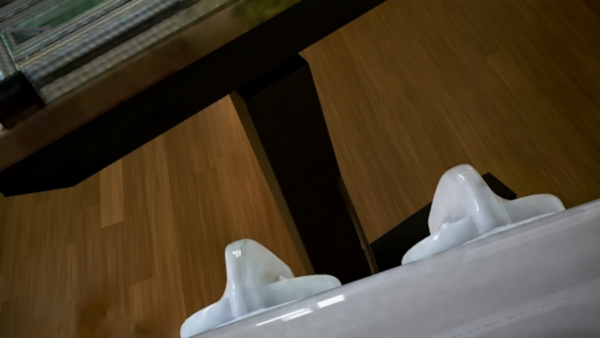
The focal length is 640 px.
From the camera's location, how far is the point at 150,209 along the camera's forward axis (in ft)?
4.765

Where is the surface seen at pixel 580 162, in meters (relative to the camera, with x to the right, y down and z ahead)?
(0.552, -0.012, 1.259)

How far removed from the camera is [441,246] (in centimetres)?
17.5

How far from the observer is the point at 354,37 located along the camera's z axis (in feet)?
5.540

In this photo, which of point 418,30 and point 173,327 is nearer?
point 173,327

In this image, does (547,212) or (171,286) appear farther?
(171,286)

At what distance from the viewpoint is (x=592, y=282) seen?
4.59 inches

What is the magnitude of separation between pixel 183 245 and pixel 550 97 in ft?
2.802

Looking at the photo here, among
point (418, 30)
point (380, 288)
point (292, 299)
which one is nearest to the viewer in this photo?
point (380, 288)

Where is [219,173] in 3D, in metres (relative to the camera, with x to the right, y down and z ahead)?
(-0.185, 0.010, 1.477)

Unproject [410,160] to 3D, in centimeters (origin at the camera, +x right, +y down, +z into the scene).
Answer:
(23.5, -1.9, 136.7)

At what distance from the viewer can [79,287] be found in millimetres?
1353

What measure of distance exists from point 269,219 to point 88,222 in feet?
1.443

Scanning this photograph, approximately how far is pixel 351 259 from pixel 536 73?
0.748m

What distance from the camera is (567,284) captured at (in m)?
0.117

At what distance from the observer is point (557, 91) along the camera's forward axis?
1395 millimetres

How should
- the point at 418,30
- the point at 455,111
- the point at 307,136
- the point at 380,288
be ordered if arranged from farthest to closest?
1. the point at 418,30
2. the point at 455,111
3. the point at 307,136
4. the point at 380,288

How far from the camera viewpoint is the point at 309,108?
737 millimetres

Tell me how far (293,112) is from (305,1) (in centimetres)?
14.3

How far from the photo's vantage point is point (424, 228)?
1.065 m

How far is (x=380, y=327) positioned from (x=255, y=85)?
1.922 ft

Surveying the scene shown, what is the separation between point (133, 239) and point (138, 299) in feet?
0.515

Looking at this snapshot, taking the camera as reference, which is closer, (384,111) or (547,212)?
(547,212)
